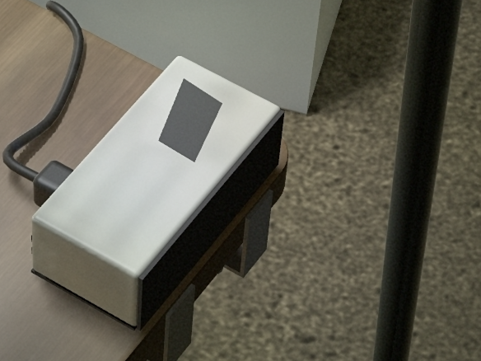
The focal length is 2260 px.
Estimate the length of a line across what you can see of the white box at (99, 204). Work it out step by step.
Physical span ≈ 14.2 cm
Edge pixels: (57, 287), (175, 57)
Span in pixels = √((175 - 57)² + (287 - 57)²) = 259 px
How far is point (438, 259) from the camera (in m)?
2.258
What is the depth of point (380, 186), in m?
2.315
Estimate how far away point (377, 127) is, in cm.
236.5
